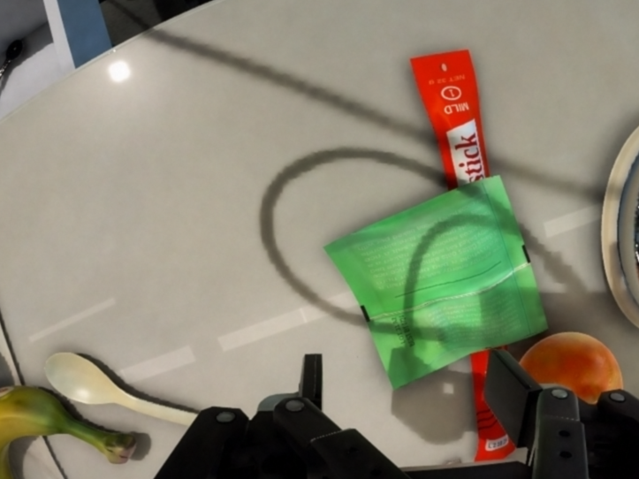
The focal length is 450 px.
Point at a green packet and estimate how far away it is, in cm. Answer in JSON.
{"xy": [457, 272], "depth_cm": 22.3}
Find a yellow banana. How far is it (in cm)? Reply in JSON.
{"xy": [5, 409], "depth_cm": 23.0}
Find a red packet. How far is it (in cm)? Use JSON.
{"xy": [461, 114], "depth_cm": 21.0}
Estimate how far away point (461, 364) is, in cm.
26.1
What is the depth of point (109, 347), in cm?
25.0
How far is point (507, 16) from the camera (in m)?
0.203
